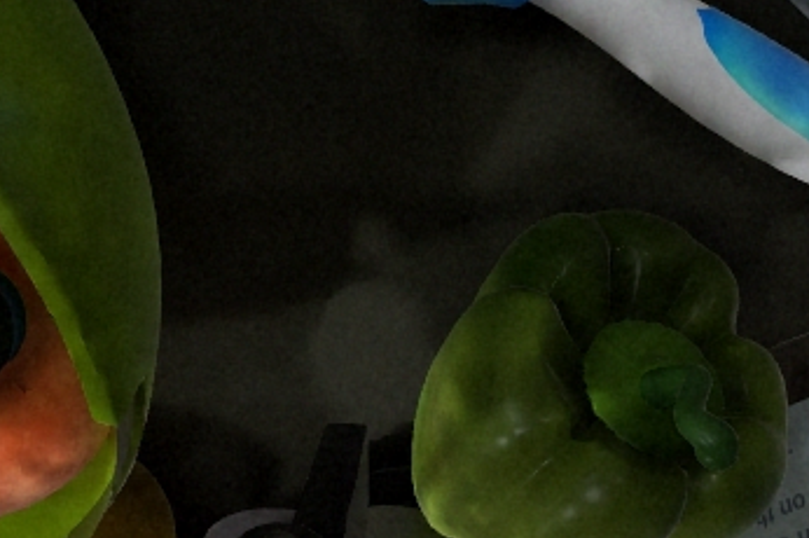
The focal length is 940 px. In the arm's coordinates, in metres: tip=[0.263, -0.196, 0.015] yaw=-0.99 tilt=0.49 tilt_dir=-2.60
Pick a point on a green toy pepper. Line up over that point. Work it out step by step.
Green toy pepper: at (564, 347)
Spot straight below the gripper: (597, 430)
Gap right in the picture ≈ -0.007 m
Gap up in the picture ≈ 0.008 m
Picture right, in the arm's axes = (cos(yaw), sin(yaw)) = (cos(-0.99), sin(-0.99)) = (0.549, -0.836)
Picture up, in the arm's axes = (-sin(yaw), cos(yaw)) = (0.836, 0.549)
Move = gap right × picture right + gap up × picture up = -0.007 × (0.549, -0.836) + 0.008 × (0.836, 0.549) = (0.003, 0.010) m
Goal = tip + move = (0.263, -0.196) + (0.003, 0.010) = (0.266, -0.186) m
Length of the move = √(0.003² + 0.010²) = 0.010 m
Lined up before the move (within 0.02 m)? 0.010 < 0.02, so yes
